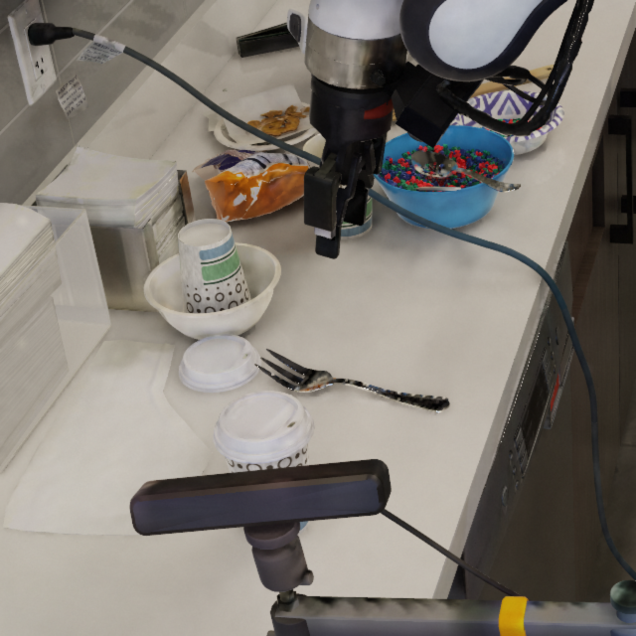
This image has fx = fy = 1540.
Could you estimate how much farther the orange snack bag at (264, 189) is from the camera than the surface at (267, 491)?
Close to 0.91 meters.

Could you estimate how much farther the surface at (592, 68) is from the camera than the surface at (377, 416)?
Close to 0.63 meters.

How distant is the orange snack bag at (264, 189) from the white sheet at (145, 436)?
Somewhere around 0.45 meters.

Is the surface at (217, 186) at less than 1 meter from the camera? Answer yes or no.
No.

Find the depth of the white sheet at (145, 436).
It's roughly 1.60 meters from the lens.

